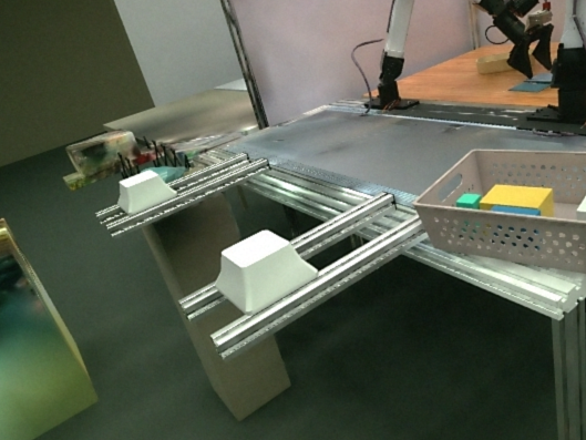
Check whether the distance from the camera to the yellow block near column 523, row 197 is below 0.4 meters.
no
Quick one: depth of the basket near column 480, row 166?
0.82 meters
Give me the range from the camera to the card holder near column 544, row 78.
1.36 meters
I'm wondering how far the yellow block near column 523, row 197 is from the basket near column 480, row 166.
0.16 meters
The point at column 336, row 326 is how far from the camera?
1.87 meters
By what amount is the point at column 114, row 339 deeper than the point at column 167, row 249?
0.90 meters
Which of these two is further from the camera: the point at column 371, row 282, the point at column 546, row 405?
the point at column 371, row 282
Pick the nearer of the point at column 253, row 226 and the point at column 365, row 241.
the point at column 365, row 241
